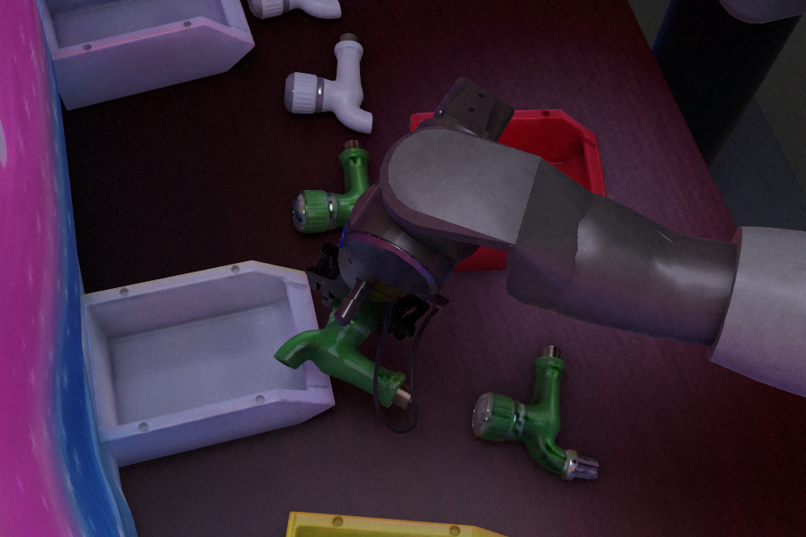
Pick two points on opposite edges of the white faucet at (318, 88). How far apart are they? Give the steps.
Real size ≈ 7.3 cm
Opposite edges: (284, 93), (360, 83)
Apparent size = sqrt((360 - 284)^2 + (93 - 83)^2) = 77 px
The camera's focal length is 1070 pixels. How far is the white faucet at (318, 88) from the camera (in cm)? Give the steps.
Depth = focal length * real size / apparent size = 1070 * 7.3 / 77 = 101.4 cm
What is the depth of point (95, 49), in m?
0.942
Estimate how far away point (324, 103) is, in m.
1.011
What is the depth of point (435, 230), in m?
0.534
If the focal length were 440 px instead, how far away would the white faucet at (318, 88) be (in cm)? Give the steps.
Depth = focal length * real size / apparent size = 440 * 7.3 / 77 = 41.7 cm
